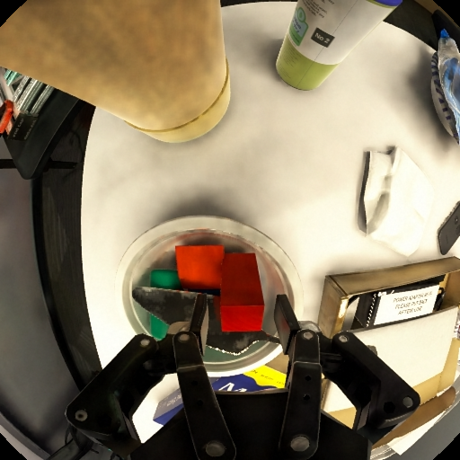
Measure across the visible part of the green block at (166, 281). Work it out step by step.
Actual size ≈ 1.7 cm
Opposite edges: (166, 289), (167, 269)
Size in pixels = √((167 - 166)² + (289 - 269)²) = 20 px
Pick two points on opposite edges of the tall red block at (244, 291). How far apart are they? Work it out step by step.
Actual size ≈ 2.8 cm
Opposite edges: (221, 291), (262, 291)
Size in pixels = 262 - 221 = 41 px
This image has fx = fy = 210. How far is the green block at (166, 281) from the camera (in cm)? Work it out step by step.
Depth = focal length · actual size / size in pixels = 210 · 1.7 / 20 = 17.9 cm
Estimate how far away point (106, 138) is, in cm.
18.1
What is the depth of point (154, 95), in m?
0.079
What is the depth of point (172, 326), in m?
0.103
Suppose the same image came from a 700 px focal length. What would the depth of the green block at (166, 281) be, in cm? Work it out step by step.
Depth = focal length · actual size / size in pixels = 700 · 1.7 / 20 = 59.5 cm
